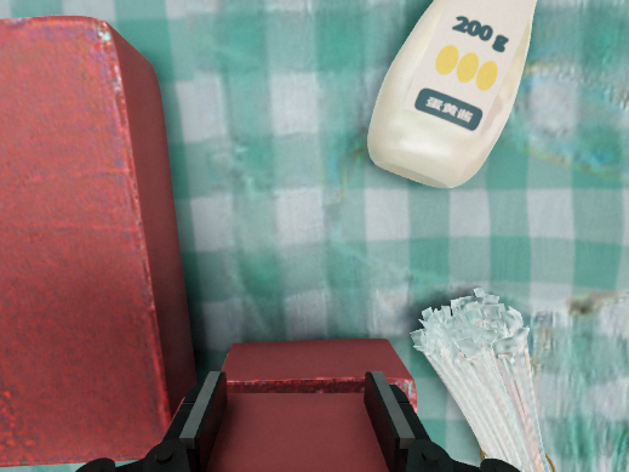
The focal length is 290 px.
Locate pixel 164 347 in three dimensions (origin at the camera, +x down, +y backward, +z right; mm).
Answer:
(62, -153, -84)

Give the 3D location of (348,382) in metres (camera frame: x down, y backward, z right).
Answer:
(0.083, -0.164, 0.018)

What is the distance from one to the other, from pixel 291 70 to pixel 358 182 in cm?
8.0

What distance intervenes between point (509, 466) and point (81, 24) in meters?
0.229

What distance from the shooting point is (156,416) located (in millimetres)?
157

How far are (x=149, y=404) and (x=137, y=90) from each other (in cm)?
17.0

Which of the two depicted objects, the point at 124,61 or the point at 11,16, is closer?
the point at 124,61

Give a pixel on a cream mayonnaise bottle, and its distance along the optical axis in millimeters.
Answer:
(458, 100), 147 millimeters

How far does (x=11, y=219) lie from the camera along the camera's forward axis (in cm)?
13.2

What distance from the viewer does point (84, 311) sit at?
143 millimetres

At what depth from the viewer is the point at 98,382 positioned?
0.494ft

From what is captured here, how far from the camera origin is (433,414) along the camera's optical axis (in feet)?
0.745

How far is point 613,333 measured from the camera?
22.2cm

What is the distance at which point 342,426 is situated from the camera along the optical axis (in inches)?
4.77

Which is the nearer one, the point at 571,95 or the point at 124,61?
the point at 124,61

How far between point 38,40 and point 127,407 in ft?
0.620

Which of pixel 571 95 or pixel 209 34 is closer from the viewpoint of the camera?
pixel 209 34

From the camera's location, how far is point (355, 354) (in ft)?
0.614
